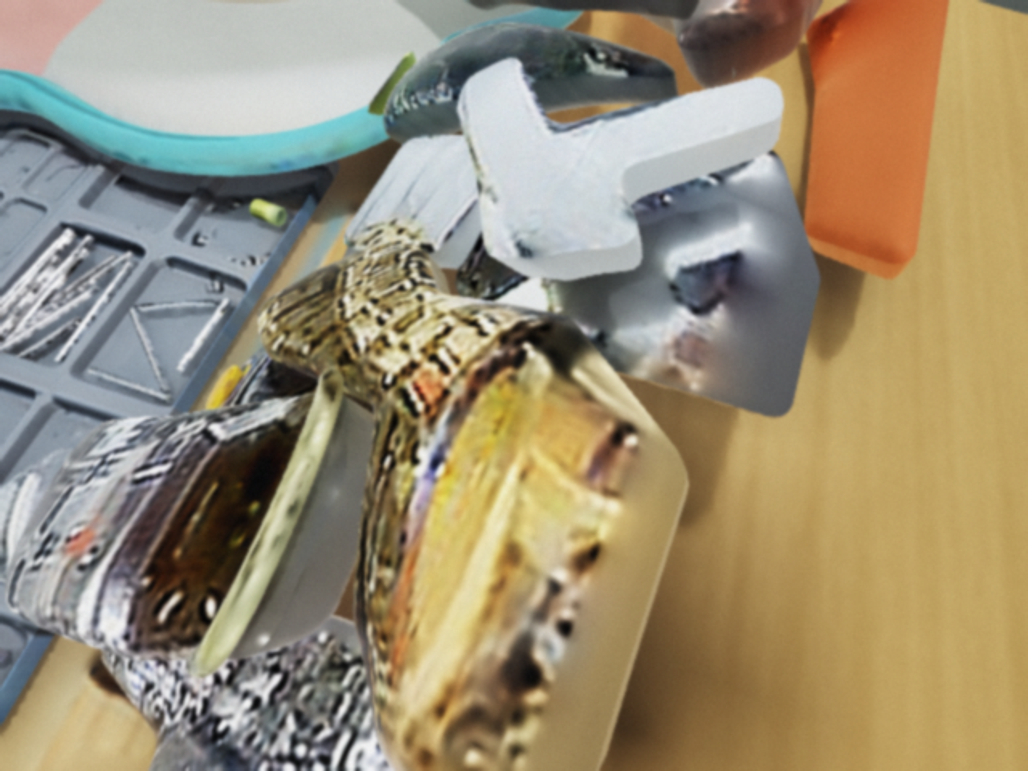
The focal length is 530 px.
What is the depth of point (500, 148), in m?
0.059
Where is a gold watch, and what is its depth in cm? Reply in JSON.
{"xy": [554, 447], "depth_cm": 4.9}
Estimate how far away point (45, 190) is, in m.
0.113
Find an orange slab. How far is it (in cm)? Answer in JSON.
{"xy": [855, 132], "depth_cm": 12.0}
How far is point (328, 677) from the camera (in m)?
0.064
